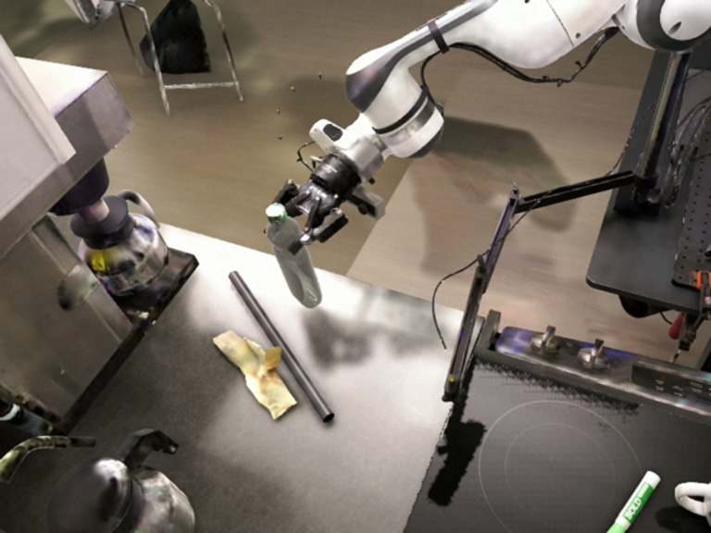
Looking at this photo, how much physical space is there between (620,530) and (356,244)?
177.0 cm

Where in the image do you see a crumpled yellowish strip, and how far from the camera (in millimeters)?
[264, 363], 1031 millimeters

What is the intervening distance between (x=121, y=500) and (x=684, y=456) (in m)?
0.788

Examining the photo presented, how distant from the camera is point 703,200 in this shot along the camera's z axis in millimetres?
1185

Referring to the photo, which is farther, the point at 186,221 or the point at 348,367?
the point at 186,221

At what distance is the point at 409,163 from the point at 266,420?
6.430 ft

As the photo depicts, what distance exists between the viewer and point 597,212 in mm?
2392

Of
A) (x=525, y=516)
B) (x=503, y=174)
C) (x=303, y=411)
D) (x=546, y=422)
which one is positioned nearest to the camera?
(x=525, y=516)

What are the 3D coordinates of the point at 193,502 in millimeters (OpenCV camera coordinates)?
(-252, 368, 907)

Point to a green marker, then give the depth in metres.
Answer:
(630,513), 0.797 metres

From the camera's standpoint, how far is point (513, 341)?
40.44 inches

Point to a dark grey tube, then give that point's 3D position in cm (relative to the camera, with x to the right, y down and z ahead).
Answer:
(253, 307), at (-19.5, 7.9, 111.0)

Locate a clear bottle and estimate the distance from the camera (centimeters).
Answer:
[299,277], 100.2 centimeters

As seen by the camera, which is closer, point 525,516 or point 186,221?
point 525,516

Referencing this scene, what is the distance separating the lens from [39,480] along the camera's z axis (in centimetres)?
96.6

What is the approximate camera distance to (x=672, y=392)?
0.938m

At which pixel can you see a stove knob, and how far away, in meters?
(587, 355), 0.972 meters

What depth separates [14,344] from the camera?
874 millimetres

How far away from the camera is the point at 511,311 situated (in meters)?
2.144

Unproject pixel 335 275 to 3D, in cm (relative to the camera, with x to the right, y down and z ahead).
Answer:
(-4.0, 1.8, 116.1)

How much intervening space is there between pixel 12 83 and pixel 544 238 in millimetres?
2091

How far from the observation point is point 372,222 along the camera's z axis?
2.532 meters
